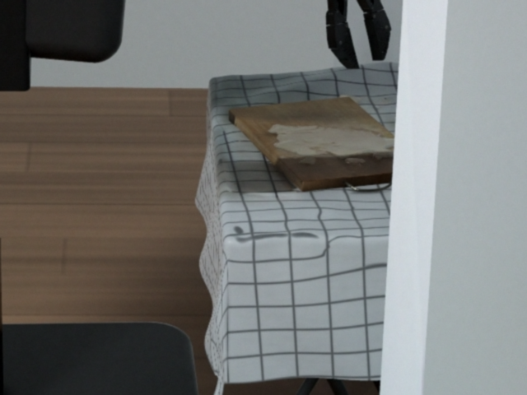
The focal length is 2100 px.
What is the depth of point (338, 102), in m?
3.190
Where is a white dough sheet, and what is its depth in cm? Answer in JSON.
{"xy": [335, 138], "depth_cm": 303.1}
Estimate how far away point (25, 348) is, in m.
3.347
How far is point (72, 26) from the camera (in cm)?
285.1
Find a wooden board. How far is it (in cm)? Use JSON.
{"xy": [296, 112], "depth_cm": 314.5}
